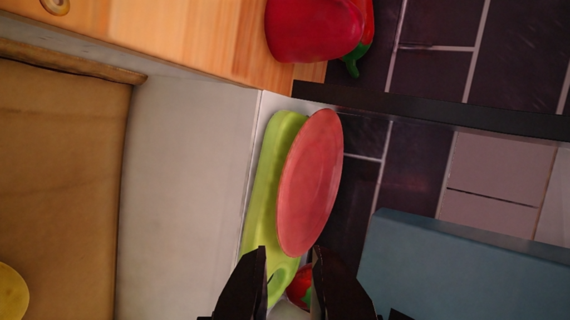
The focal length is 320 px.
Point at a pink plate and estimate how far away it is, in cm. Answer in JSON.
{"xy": [310, 178], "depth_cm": 22.0}
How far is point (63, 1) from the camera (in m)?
0.084
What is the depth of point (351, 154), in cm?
26.8
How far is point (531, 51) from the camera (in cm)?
18.3
